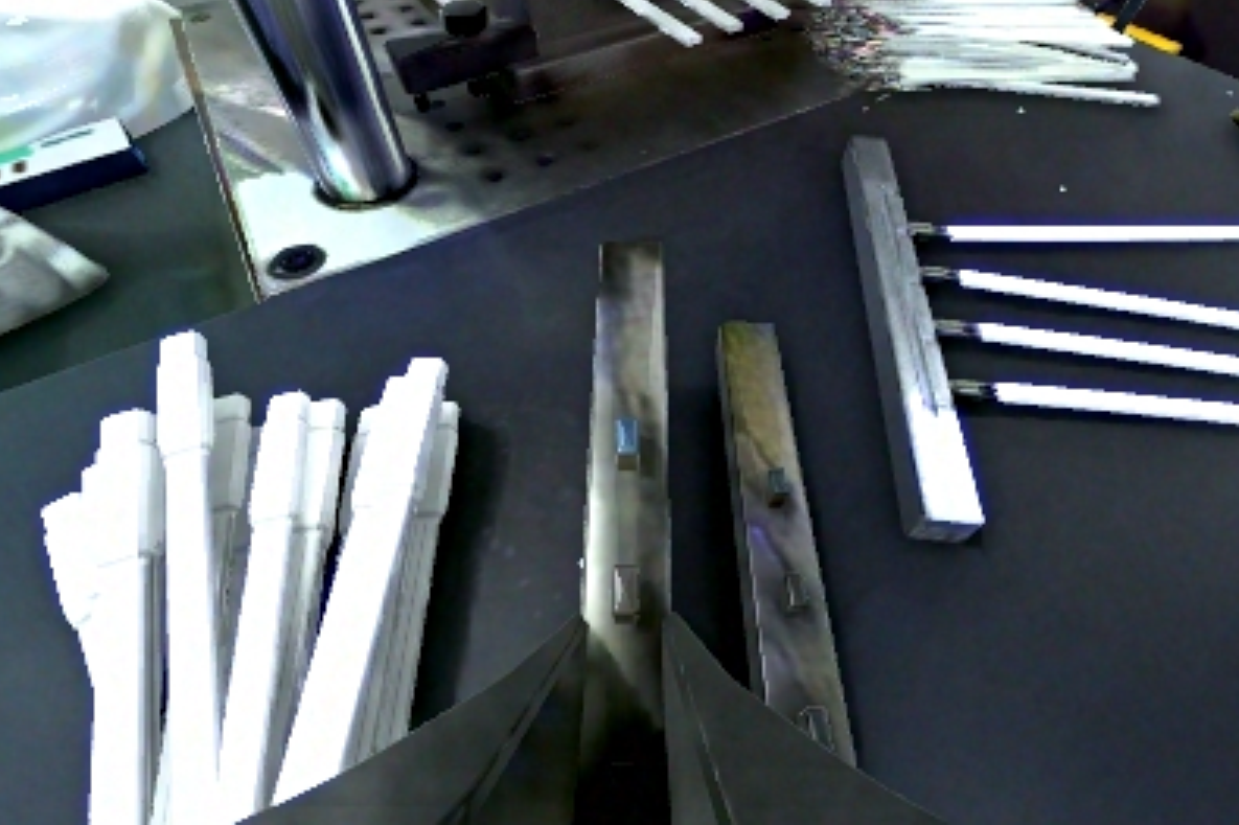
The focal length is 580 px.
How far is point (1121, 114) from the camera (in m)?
0.317
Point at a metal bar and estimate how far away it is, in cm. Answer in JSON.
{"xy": [635, 726], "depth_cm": 9.2}
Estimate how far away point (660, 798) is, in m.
0.088
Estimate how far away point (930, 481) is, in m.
0.163
